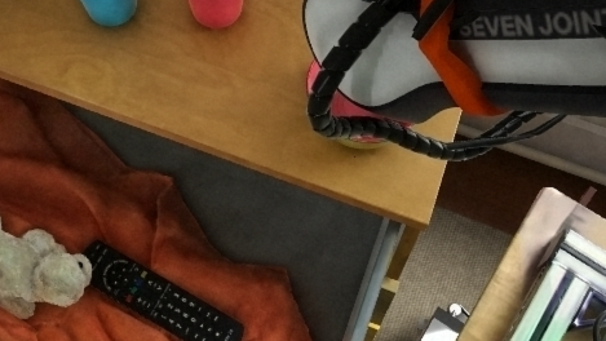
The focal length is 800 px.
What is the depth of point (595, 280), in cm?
76.0
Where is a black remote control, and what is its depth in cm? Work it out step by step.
Location: (189, 308)
Opposite edges: (148, 319), (171, 281)
Size in pixels = √((171 − 148)² + (319 − 281)²) = 44 px
Physical size ≈ 5.0 cm
Distance from the camera = focal length × physical size ÷ size in pixels = 800 × 5.0 ÷ 44 = 90.9 cm
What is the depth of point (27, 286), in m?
0.903
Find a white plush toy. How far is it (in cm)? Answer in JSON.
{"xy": [43, 278], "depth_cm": 88.6}
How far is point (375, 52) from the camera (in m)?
0.355
